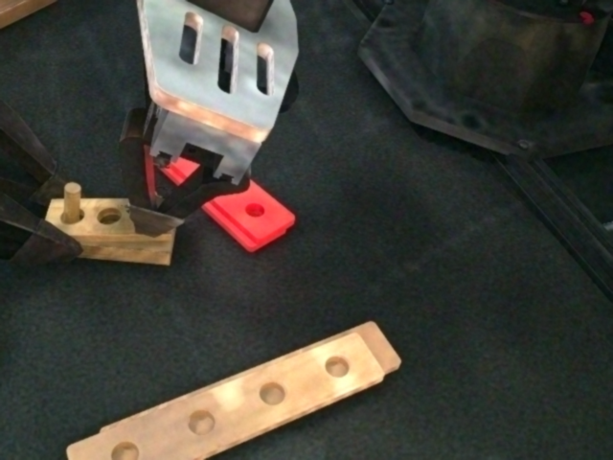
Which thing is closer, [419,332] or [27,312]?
[27,312]

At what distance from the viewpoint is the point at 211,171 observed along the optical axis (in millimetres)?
293

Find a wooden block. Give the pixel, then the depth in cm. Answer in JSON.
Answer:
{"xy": [309, 376], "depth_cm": 33.5}

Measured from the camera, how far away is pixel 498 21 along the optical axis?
0.457 m

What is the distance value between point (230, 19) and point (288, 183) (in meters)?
0.183

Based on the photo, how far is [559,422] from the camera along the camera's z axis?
35.2cm

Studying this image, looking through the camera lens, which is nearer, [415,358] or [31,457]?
[31,457]

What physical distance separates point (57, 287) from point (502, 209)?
0.282 meters

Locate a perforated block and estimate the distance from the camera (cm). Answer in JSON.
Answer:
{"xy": [265, 228], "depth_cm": 39.8}

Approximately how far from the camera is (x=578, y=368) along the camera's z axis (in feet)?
1.239

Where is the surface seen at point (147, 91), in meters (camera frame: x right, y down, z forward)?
(-0.079, -0.069, 0.342)

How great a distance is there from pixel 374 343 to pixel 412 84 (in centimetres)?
21.9

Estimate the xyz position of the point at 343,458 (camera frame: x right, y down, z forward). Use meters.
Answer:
(0.017, 0.107, 0.321)

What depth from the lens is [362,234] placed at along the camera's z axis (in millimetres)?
423

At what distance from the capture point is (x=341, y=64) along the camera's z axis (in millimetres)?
549

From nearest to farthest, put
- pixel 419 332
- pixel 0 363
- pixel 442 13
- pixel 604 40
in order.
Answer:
pixel 0 363 → pixel 419 332 → pixel 442 13 → pixel 604 40

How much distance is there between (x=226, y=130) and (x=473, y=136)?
0.282 m

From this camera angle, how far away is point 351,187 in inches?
17.75

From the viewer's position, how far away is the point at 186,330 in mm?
356
